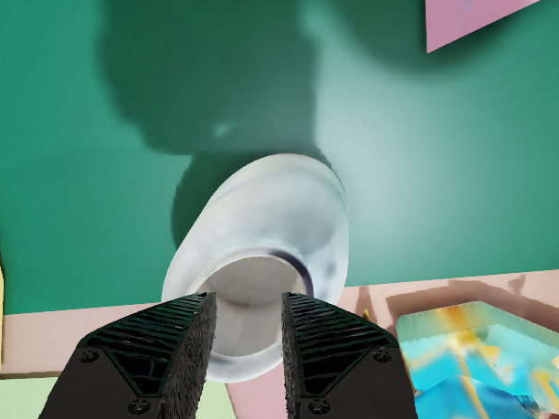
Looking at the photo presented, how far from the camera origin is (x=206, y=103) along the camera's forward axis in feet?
0.92

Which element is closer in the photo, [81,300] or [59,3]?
[59,3]

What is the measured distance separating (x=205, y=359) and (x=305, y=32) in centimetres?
16.3

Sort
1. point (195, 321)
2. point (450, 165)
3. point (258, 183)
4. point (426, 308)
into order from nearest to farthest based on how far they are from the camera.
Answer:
point (195, 321) < point (258, 183) < point (450, 165) < point (426, 308)

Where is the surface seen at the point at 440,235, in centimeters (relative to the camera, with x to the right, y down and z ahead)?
(8.2, 1.4, 30.0)

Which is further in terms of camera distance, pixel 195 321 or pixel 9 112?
pixel 9 112

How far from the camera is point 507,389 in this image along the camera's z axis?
28.2 centimetres

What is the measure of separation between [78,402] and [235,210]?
0.11 meters

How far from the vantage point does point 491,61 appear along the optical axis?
27.3cm

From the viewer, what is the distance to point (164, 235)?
302 millimetres

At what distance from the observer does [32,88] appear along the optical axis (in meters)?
0.28

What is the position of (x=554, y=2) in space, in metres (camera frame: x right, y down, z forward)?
(0.124, -0.093, 0.265)

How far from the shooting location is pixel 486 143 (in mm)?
285

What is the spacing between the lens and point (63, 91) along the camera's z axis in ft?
0.92

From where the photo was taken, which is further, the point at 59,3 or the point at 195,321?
the point at 59,3

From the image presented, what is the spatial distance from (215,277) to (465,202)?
0.13m

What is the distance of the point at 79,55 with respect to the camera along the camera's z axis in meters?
0.28

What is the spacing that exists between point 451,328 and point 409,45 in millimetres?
136

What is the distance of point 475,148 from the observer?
0.937 feet

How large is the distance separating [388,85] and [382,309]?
0.12 m

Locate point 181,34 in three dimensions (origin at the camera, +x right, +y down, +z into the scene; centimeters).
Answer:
(-4.5, -8.1, 27.1)

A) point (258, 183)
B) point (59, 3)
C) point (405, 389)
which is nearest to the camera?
point (405, 389)

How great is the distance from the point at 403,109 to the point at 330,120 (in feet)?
0.12
